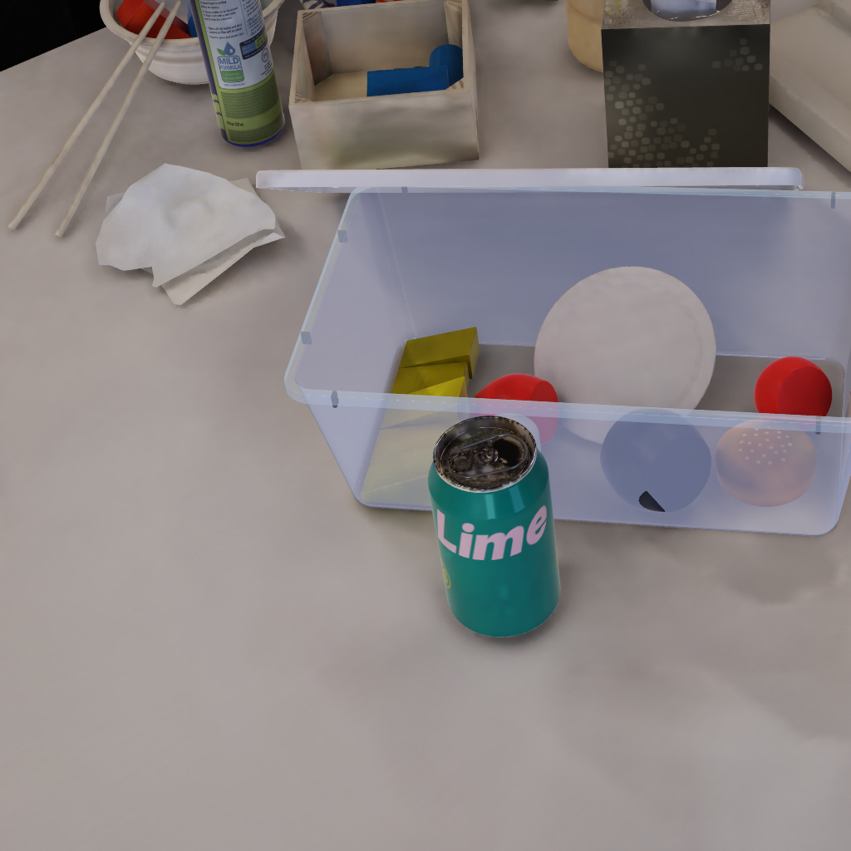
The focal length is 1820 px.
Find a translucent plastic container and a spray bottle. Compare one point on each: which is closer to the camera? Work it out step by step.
Translucent plastic container: pixel (694, 177), depth ≈ 107.2 cm
Spray bottle: pixel (253, 100), depth ≈ 134.6 cm
Compare the depths: 107.2 < 134.6
Answer: translucent plastic container
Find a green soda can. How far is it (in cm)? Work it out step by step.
Pixel: (478, 518)
Edge pixels: (477, 416), (514, 635)
Apparent span = sqrt((514 - 477)^2 + (635 - 416)^2) = 222 px
Physical span ≈ 12.5 cm
Depth = focal length * physical span / apparent span = 1820 * 12.5 / 222 = 102.5 cm
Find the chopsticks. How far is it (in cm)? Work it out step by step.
Pixel: (16, 221)
Edge pixels: (10, 230), (164, 3)
Apparent span = sqrt((164 - 10)^2 + (230 - 3)^2) = 274 px
Physical span ≈ 21.8 cm
Depth = focal length * physical span / apparent span = 1820 * 21.8 / 274 = 144.8 cm
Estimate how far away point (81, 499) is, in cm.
112.8
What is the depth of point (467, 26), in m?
1.349
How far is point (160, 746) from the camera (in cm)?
98.5
